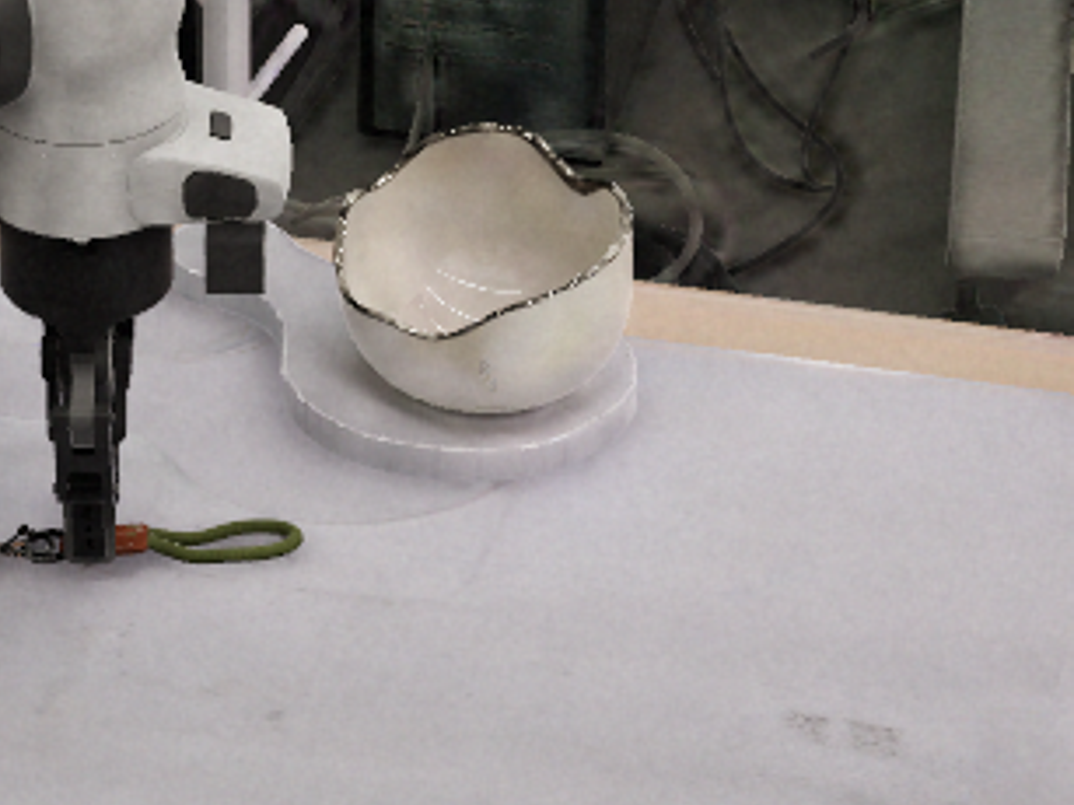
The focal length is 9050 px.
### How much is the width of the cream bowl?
Around 0.13 metres across.

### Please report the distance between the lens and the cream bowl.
The cream bowl sits about 4.06 metres away.

